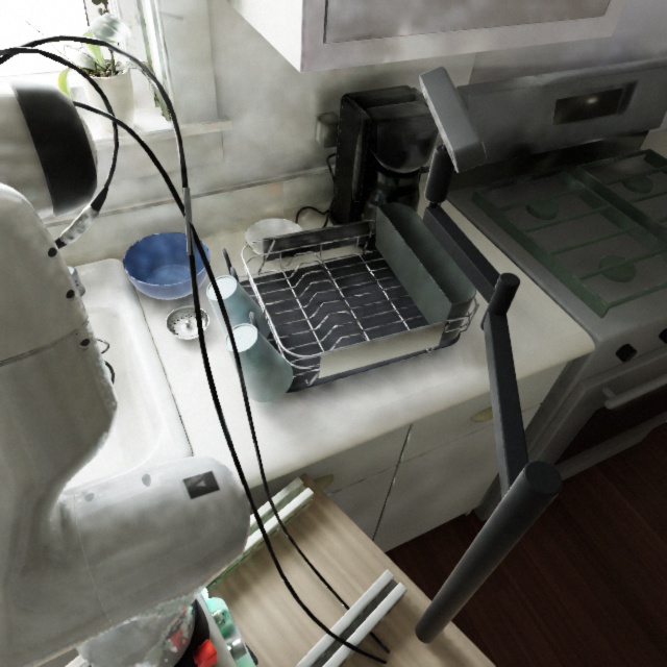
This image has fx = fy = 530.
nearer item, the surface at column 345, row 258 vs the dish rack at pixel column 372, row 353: The dish rack at pixel column 372, row 353
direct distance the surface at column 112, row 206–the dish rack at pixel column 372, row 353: 64.6 centimetres
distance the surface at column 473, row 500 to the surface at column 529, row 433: 33.6 centimetres
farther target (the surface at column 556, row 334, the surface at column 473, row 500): The surface at column 473, row 500
